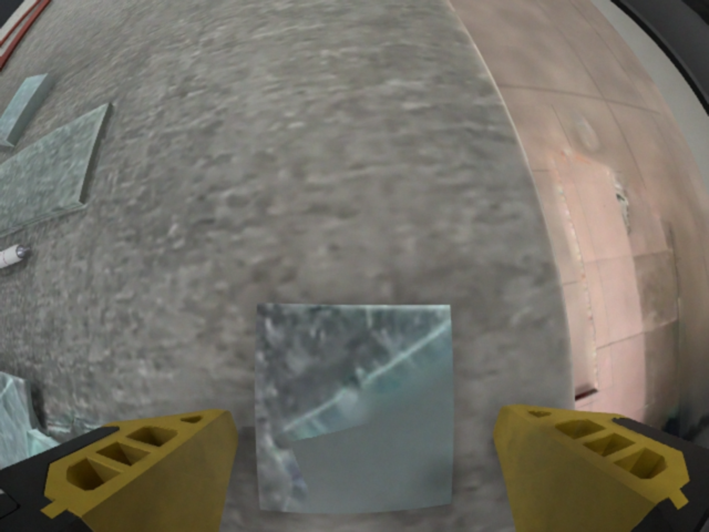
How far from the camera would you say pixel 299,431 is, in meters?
0.089 meters, roughly.
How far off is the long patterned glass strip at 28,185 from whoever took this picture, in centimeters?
That's 11.7 centimeters.
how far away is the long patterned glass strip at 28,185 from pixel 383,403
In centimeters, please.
23.7 centimeters
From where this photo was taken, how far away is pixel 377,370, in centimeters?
About 9.3 centimeters.
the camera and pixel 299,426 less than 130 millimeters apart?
yes
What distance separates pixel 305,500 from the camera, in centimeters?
8.4 centimeters or so.
